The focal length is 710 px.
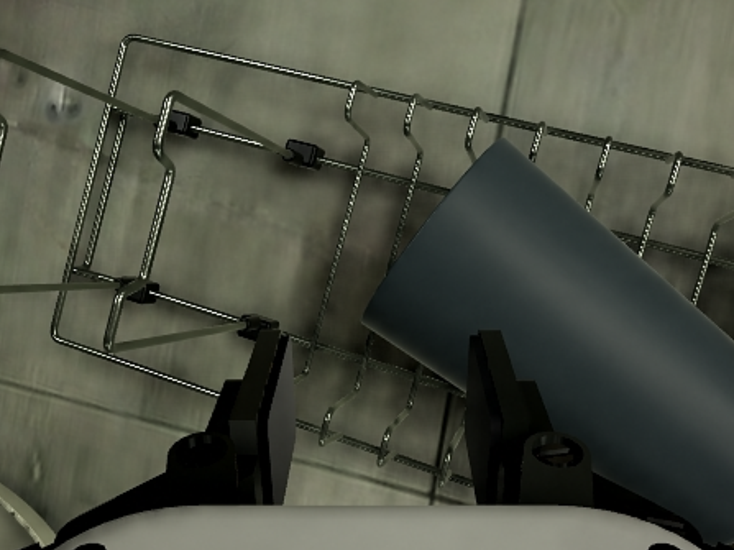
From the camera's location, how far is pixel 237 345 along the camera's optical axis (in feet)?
1.177

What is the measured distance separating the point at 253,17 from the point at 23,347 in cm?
21.6

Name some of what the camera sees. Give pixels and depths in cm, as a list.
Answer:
- wire dish rack (146, 293): 35.4 cm

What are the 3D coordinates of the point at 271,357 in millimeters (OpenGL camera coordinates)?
(-21, -18, -156)

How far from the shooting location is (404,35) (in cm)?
33.8

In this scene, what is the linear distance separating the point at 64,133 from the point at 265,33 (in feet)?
0.406

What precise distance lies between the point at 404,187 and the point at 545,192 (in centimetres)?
10.6

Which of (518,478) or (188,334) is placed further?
(188,334)

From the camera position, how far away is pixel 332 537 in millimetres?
96

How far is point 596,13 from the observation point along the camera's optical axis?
31.5 centimetres

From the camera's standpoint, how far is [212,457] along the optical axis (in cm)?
13.0

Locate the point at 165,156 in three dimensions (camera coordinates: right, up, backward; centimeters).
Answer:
(-6.4, 3.7, -22.6)

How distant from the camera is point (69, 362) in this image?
0.384 meters

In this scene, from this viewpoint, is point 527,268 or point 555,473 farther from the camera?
point 527,268

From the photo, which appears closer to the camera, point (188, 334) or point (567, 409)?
point (567, 409)

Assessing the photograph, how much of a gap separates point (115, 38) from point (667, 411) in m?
0.323

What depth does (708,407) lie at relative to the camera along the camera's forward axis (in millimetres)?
225

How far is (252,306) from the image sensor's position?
35.7cm
